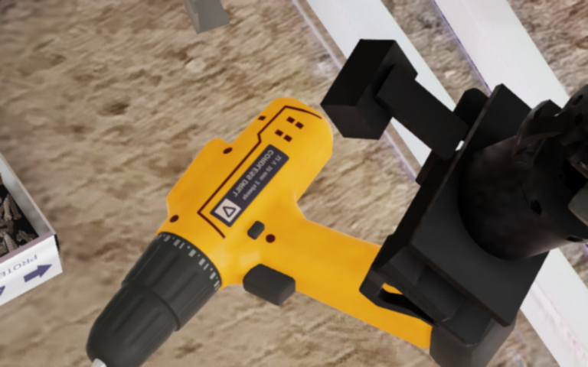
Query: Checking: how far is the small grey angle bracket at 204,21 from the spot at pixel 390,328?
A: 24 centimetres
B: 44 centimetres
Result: A
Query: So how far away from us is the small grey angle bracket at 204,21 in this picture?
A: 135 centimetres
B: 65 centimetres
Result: A
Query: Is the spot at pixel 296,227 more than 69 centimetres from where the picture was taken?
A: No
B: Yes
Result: B
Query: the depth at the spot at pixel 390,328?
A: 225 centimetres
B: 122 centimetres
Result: B
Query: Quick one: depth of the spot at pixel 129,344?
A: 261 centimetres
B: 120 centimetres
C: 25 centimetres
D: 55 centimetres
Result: B
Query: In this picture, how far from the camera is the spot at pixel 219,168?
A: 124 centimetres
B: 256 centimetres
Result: A
